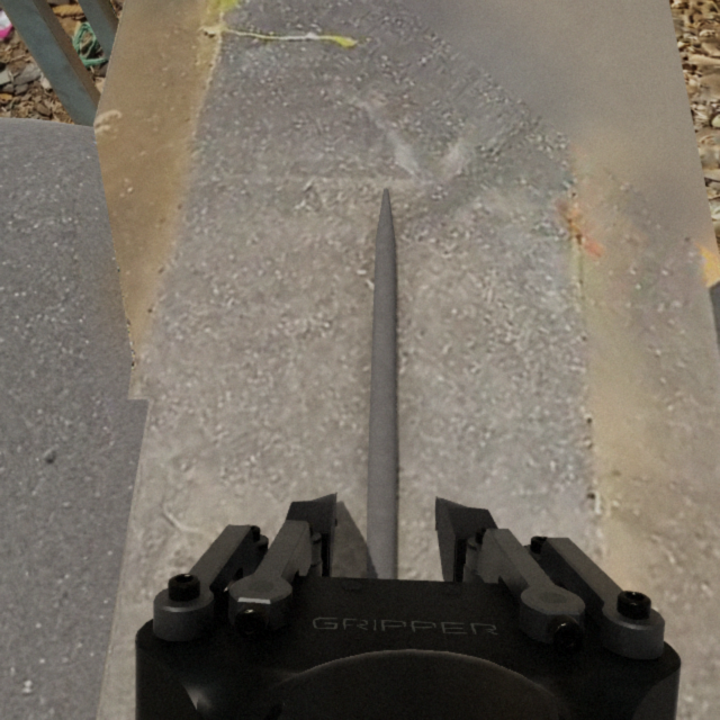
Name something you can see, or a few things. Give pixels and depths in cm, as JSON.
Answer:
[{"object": "long thin grey rod", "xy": [384, 342], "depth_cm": 25.2}]

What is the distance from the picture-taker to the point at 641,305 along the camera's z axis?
10.49 inches

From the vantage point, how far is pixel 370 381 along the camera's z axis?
0.829 ft

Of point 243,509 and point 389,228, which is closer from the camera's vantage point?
point 243,509

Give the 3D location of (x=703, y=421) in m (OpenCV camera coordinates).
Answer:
(0.126, 0.023, 0.246)

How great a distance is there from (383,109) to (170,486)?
0.192m

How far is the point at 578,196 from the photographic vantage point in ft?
0.946

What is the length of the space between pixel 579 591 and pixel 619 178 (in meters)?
0.216

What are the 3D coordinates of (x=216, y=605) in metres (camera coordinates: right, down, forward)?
(-0.027, 0.046, 0.125)

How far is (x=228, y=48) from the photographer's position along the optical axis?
12.78 inches

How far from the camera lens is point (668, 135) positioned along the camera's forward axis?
30.3 centimetres

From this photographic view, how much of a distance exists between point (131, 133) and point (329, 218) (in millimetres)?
102

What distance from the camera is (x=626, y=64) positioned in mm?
321

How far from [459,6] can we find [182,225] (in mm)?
183

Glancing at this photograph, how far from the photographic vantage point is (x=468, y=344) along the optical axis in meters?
0.259

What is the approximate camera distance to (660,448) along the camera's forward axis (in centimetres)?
24.2

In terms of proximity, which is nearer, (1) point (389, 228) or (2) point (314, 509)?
(2) point (314, 509)

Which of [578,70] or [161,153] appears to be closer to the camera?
[161,153]
